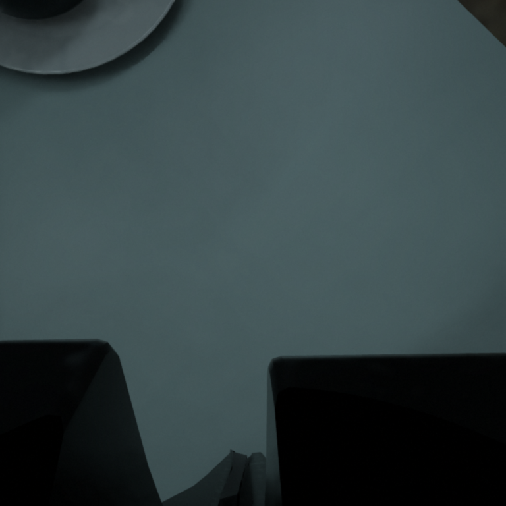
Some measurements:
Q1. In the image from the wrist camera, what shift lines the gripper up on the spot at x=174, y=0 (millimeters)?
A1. left: 37 mm / up: 120 mm

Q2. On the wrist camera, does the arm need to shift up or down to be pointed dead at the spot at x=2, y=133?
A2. up

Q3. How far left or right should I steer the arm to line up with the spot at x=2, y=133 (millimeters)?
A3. left: 125 mm

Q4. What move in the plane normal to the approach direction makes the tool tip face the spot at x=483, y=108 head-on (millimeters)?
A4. right: 120 mm / up: 71 mm

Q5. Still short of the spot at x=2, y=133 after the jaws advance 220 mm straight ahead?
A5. no

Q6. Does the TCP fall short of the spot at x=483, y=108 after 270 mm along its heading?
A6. no

